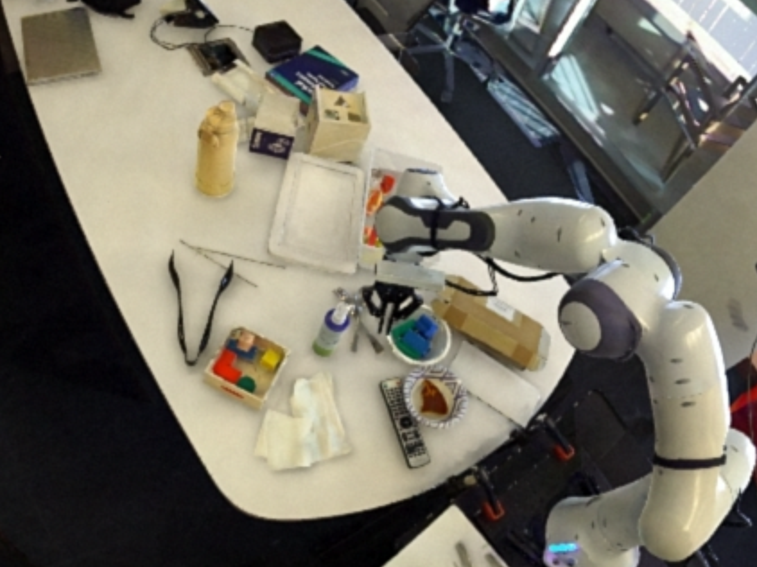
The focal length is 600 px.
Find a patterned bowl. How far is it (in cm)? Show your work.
Pixel: (445, 384)
Edge pixels: (411, 371), (458, 419)
Span in pixels = √((458 - 411)² + (419 - 371)²) = 67 px
Physical span ≈ 15.0 cm
Distance = focal length · physical span / span in pixels = 600 · 15.0 / 67 = 134.3 cm
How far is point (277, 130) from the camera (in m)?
1.498
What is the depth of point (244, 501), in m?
1.073
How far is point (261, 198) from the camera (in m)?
1.502
